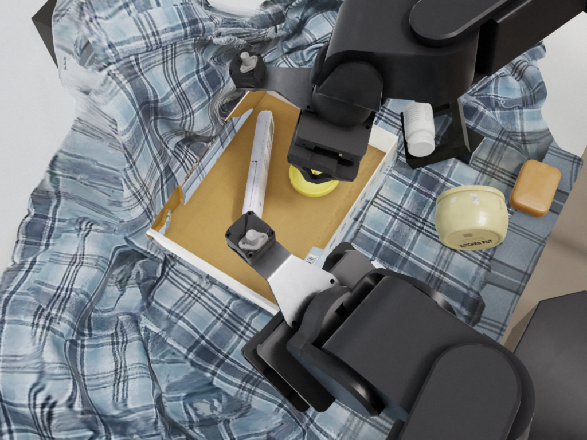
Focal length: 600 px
the orange rounded block located at 527,188 / the pale yellow round pot located at 465,216 distance - 11cm
camera-to-orange rounded block located at 527,188 distance - 67cm
the surface at 313,181 depth from viewpoint - 63cm
the white pill bottle located at 416,118 z-depth - 67cm
depth excess of the long white case located at 257,197 over the surface at 278,282 - 25cm
the pale yellow round pot located at 465,216 vs the surface at 417,403 nearer - the surface at 417,403
the surface at 461,438 camera distance - 27cm
